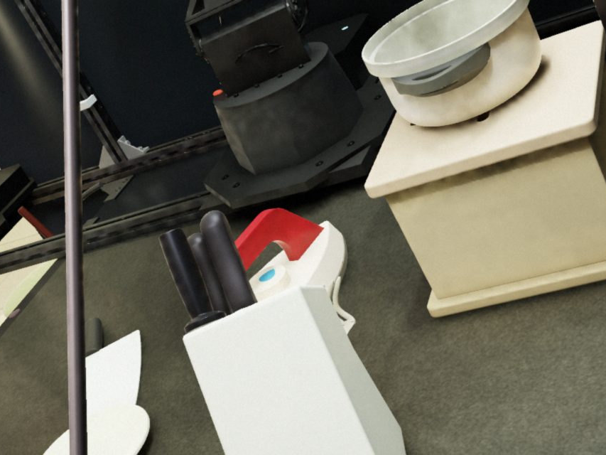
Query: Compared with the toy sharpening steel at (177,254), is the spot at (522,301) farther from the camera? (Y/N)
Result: Y
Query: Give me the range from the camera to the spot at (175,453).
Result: 28.3 inches
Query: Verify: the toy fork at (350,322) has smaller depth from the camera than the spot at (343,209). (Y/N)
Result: Y
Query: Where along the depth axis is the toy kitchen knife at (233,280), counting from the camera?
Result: 21.8 inches
